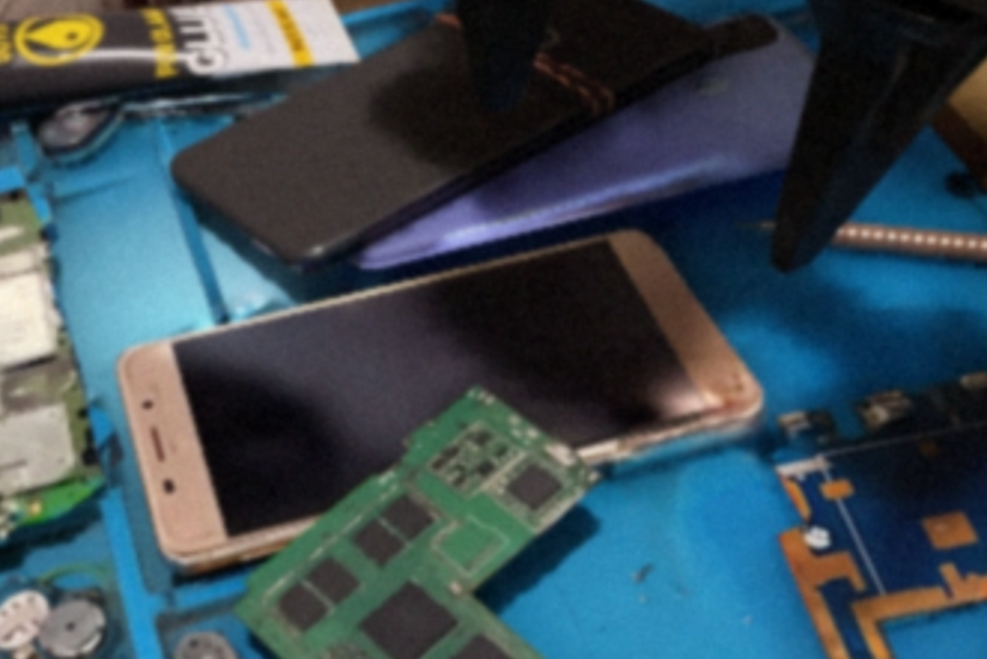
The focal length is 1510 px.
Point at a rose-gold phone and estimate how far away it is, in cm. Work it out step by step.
Location: (287, 386)
Edges: (137, 466), (713, 322)
Span in pixels = √((713 - 137)² + (466 - 322)²) = 594 px
True span ≈ 15.3 cm
Distance from the camera = focal length · true span / span in pixels = 1510 · 15.3 / 594 = 38.9 cm
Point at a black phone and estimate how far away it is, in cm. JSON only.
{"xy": [365, 174], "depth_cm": 42.9}
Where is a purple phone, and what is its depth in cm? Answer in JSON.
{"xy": [675, 150], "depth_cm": 43.7}
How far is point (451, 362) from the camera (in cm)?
39.0
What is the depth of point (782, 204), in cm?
29.6
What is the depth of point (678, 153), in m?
0.44
